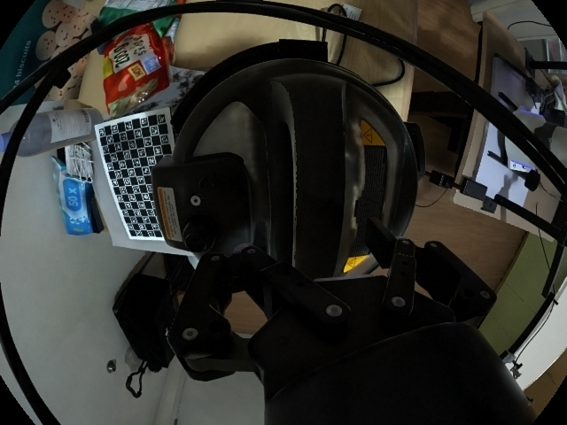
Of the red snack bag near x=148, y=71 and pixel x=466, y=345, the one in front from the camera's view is pixel x=466, y=345.
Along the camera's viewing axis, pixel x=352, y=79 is 16.1cm out.
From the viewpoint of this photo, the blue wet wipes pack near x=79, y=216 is 41.2cm away.
